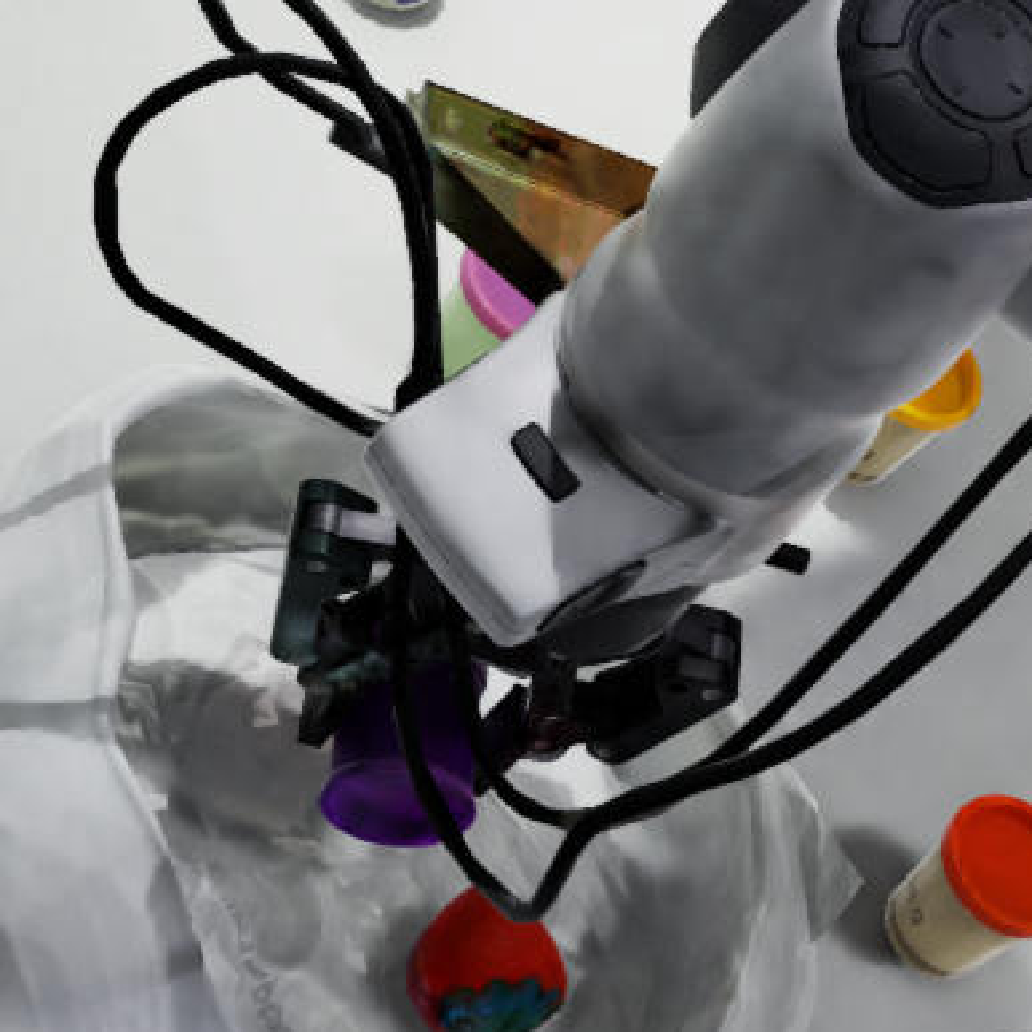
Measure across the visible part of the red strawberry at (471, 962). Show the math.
Physical span ≈ 4.6 cm
Edge pixels: (432, 922), (536, 1027)
Apparent span = sqrt((536 - 432)^2 + (1027 - 922)^2) = 148 px
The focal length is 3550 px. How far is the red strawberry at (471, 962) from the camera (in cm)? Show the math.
Distance = focal length * physical span / apparent span = 3550 * 4.6 / 148 = 110.3 cm
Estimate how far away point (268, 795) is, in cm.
110.6
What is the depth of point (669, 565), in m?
0.911
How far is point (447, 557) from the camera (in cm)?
88.4
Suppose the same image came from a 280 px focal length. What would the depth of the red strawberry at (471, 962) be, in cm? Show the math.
Distance = focal length * physical span / apparent span = 280 * 4.6 / 148 = 8.7 cm
